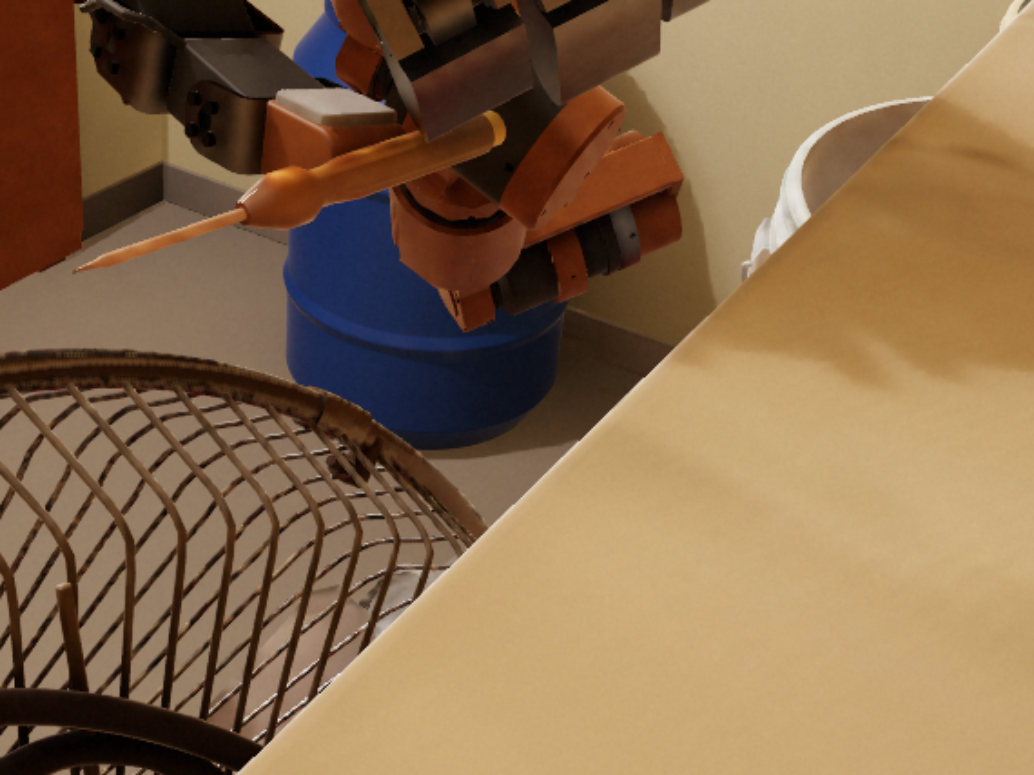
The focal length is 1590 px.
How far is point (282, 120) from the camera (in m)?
0.394
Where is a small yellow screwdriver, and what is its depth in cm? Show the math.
Pixel: (292, 187)
Endpoints: (279, 170), (297, 226)
Size in the image = sqrt((297 - 279)^2 + (226 - 170)^2) = 59 px
Physical size ≈ 1.3 cm
Distance = focal length * physical size / size in the image = 1590 * 1.3 / 59 = 35.0 cm
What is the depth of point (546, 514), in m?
0.249
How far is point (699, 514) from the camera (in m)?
0.254
